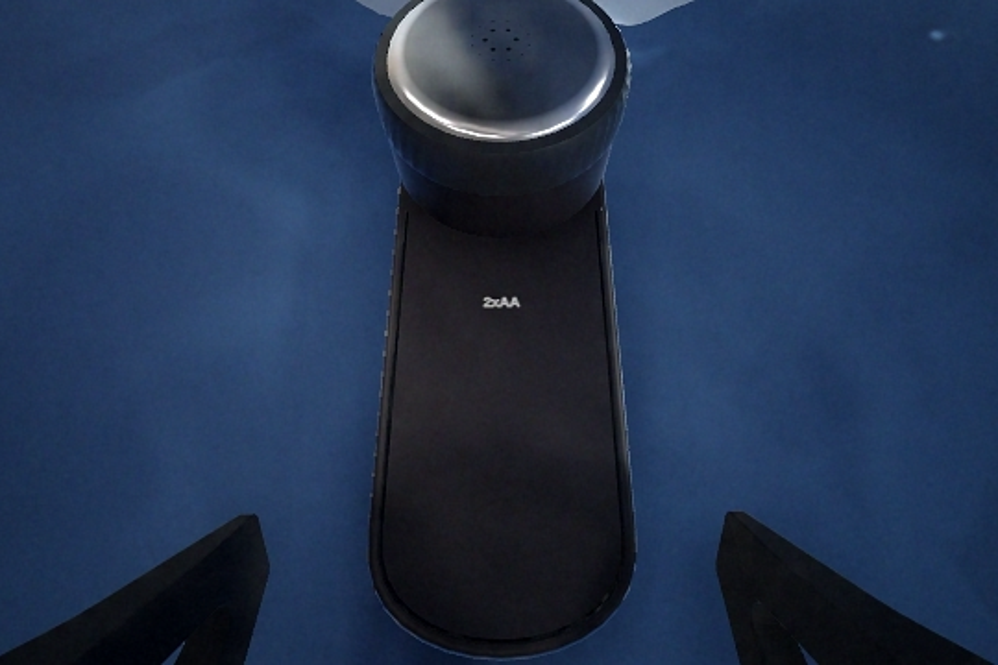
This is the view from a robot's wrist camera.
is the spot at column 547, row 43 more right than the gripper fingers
Yes.
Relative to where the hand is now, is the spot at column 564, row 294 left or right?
From what I can see, right.
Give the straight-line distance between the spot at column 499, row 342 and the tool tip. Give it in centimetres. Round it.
I estimate 4 cm.
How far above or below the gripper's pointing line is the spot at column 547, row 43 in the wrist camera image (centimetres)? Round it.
Nudge it 8 cm up.
